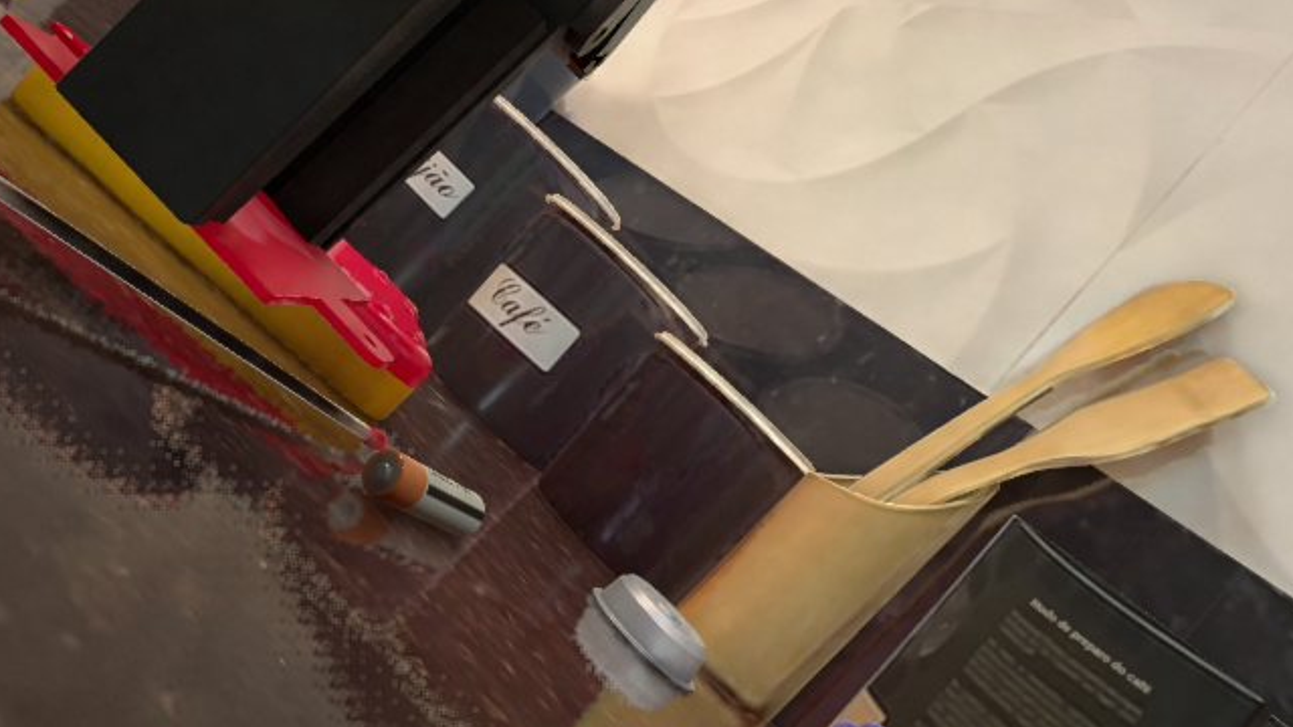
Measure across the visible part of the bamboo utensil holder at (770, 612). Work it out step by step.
True size ≈ 6.6 cm
Opposite edges: (778, 503), (882, 607)
Size in pixels = sqrt((882 - 778)^2 + (607 - 503)^2) = 147 px
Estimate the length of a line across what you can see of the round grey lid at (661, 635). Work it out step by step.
True size ≈ 4.7 cm
Opposite edges: (610, 584), (696, 671)
Size in pixels = sqrt((696 - 610)^2 + (671 - 584)^2) = 122 px
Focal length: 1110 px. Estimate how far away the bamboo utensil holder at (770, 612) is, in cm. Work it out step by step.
Depth = focal length * true size / size in pixels = 1110 * 6.6 / 147 = 49.8 cm
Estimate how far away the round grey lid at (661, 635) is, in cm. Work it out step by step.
Depth = focal length * true size / size in pixels = 1110 * 4.7 / 122 = 42.8 cm
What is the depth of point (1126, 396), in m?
0.533
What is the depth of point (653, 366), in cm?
56.9
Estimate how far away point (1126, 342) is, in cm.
54.7
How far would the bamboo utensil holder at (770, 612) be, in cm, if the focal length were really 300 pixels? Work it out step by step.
Depth = focal length * true size / size in pixels = 300 * 6.6 / 147 = 13.5 cm
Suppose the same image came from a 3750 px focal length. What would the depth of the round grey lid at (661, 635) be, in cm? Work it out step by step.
Depth = focal length * true size / size in pixels = 3750 * 4.7 / 122 = 144.5 cm
